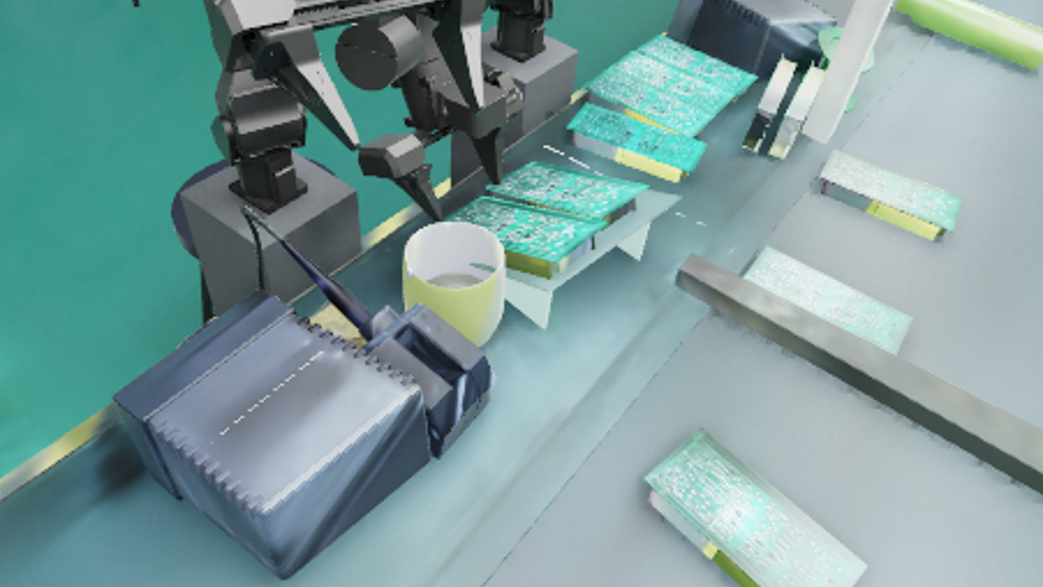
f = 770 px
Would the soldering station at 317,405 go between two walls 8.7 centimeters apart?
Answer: No
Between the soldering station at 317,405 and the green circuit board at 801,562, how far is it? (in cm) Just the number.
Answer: 40.9
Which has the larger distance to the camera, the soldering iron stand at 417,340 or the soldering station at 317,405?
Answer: soldering iron stand
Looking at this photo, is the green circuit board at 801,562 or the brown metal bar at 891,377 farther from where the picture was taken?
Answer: brown metal bar
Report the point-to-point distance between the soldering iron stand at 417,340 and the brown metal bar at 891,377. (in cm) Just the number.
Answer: 47.4
